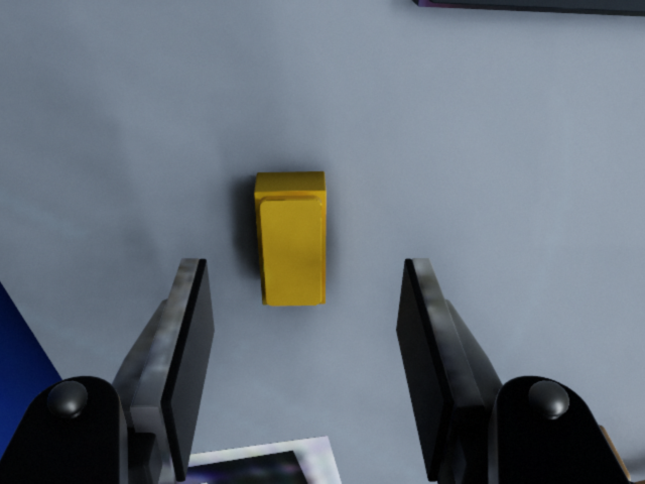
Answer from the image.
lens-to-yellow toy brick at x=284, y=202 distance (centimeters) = 12
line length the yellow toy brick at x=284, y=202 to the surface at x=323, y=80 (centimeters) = 3
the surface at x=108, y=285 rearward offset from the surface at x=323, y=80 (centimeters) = 3
